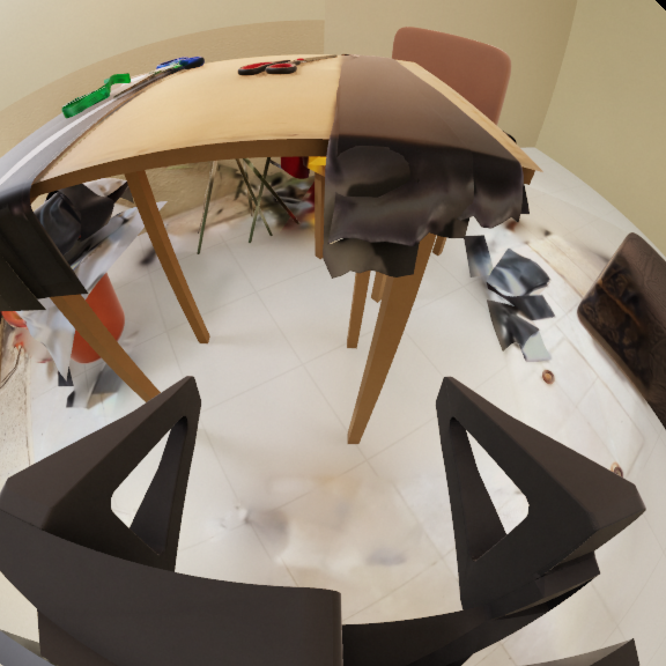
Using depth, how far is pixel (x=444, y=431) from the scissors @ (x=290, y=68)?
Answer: Approximately 44.0 cm.
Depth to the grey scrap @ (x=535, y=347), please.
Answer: Approximately 122.0 cm.
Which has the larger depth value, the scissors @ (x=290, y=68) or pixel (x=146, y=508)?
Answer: The scissors @ (x=290, y=68).
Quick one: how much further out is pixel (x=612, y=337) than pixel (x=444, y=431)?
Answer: Approximately 106.3 cm.
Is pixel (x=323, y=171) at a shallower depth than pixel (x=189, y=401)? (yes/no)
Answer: No.
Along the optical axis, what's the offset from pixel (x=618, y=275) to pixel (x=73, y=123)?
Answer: Approximately -78.1 cm.
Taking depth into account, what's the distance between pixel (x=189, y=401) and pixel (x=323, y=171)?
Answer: Approximately 108.2 cm.
